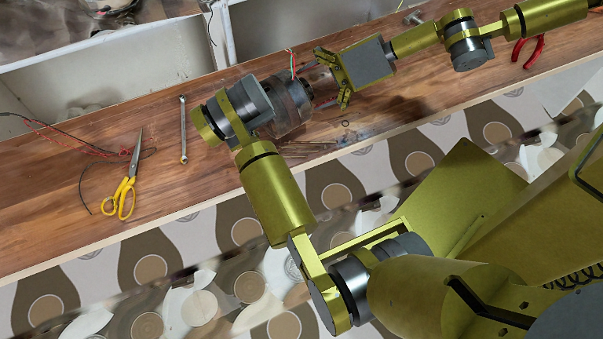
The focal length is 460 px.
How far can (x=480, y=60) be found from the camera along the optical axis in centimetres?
85.5

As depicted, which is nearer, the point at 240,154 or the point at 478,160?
the point at 240,154

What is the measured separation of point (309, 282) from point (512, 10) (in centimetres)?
62.8

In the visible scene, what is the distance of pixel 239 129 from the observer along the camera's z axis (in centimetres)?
62.3

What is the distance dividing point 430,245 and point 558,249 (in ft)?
1.27

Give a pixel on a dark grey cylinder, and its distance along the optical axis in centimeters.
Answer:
(302, 103), 98.6 centimeters

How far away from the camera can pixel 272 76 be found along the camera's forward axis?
1003 millimetres

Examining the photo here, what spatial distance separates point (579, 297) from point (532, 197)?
20.71 inches

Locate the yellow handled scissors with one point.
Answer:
(133, 172)

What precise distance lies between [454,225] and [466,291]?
33.59 inches

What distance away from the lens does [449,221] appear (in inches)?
46.15

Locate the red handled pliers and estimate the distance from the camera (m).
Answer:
(538, 51), 1.172 m

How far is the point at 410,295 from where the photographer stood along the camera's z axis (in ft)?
1.25

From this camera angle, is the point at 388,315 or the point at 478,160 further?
the point at 478,160

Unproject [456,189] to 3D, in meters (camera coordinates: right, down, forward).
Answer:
(0.405, 0.052, 1.210)

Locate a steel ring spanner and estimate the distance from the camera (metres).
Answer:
(182, 121), 1.072 metres

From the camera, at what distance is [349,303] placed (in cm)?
52.2

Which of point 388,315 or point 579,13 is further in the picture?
point 579,13

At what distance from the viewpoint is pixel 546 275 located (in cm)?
86.0

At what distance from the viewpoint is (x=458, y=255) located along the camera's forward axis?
1087mm

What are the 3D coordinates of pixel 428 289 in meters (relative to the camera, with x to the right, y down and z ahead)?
(0.098, 0.093, 0.358)
